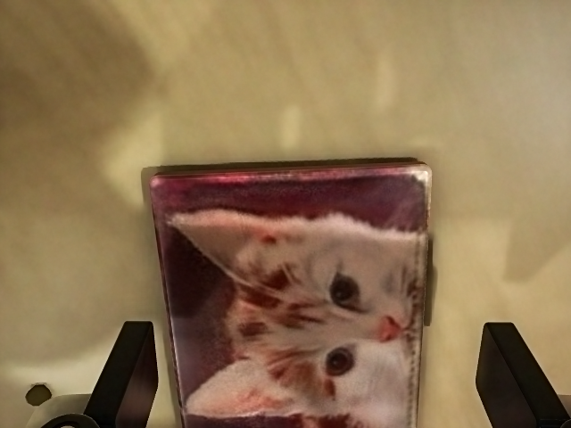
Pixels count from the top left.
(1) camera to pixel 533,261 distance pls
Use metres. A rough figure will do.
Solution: 0.17 m
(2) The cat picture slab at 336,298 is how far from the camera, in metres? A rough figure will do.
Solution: 0.17 m
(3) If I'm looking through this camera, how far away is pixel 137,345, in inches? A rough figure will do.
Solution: 6 in
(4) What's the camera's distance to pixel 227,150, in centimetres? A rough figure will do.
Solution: 16 cm
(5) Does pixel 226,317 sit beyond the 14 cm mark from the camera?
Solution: Yes
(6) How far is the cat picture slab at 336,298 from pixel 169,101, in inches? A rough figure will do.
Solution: 3 in
